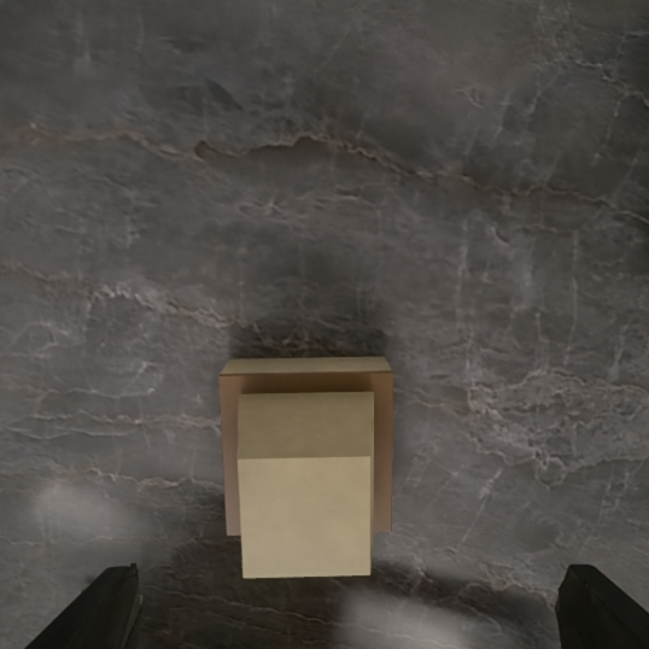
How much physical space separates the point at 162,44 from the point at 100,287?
74 millimetres

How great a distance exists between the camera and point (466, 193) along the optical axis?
0.160 m

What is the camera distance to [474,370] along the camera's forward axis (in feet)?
0.557

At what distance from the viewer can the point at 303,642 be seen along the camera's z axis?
0.186m

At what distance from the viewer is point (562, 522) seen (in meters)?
0.180

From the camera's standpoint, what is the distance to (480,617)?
18.6 cm

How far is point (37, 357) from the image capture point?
6.57 inches

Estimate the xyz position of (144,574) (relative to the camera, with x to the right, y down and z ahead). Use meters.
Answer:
(-0.062, 0.087, 0.181)

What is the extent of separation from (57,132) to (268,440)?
111 millimetres

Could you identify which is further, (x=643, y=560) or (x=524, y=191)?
(x=643, y=560)

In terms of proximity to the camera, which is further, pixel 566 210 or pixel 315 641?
pixel 315 641

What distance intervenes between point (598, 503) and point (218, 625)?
0.139 meters

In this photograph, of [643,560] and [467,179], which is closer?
[467,179]

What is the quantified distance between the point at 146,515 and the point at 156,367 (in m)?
0.052

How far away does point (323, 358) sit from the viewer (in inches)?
6.55

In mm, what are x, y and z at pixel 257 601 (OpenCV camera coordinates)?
(-23, 97, 183)

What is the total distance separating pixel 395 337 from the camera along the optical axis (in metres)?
0.167
